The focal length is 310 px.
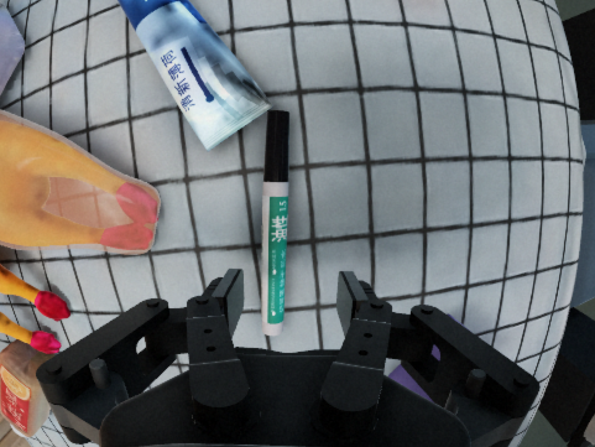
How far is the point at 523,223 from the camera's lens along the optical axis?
0.195 m

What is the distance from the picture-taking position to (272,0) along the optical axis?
163 mm

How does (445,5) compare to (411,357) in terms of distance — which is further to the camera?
(445,5)

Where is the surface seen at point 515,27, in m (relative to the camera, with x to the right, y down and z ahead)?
(0.171, -0.152, 0.163)

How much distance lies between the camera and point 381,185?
189 mm

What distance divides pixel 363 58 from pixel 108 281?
0.239 metres

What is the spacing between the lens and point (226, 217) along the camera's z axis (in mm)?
192

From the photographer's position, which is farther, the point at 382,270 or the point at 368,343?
the point at 382,270

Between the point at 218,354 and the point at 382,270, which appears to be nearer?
the point at 218,354

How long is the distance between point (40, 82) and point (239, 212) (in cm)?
20.2

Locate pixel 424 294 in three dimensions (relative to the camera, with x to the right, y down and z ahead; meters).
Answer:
(0.092, 0.051, 0.205)

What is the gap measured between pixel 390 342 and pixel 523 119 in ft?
0.648

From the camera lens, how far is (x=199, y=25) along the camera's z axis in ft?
0.490

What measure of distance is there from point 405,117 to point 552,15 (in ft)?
0.635

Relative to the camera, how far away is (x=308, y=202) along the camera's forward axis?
0.625ft

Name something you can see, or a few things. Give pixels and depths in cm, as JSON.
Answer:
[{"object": "pen", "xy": [275, 325], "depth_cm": 19.2}]

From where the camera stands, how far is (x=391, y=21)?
166 mm

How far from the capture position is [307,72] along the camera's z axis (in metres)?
0.174
